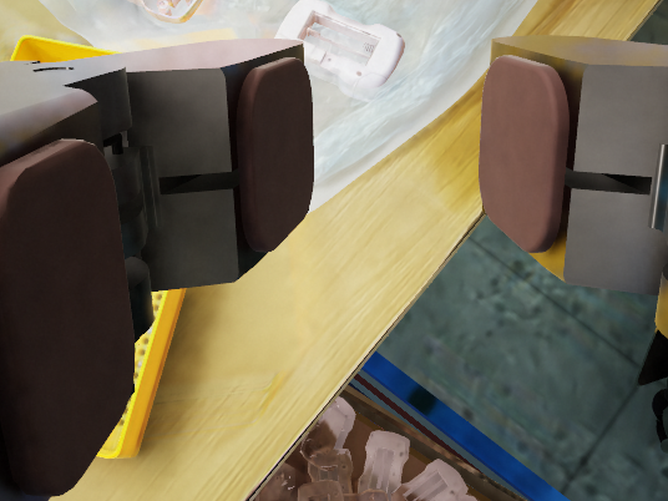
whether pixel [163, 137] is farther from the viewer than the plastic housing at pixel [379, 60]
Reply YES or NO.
NO
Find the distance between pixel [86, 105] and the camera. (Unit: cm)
About 7.1 cm from the camera.
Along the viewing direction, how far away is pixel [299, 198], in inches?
About 5.2 in.
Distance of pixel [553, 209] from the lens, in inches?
Estimated at 4.3 in.
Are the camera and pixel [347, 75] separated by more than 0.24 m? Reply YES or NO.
YES
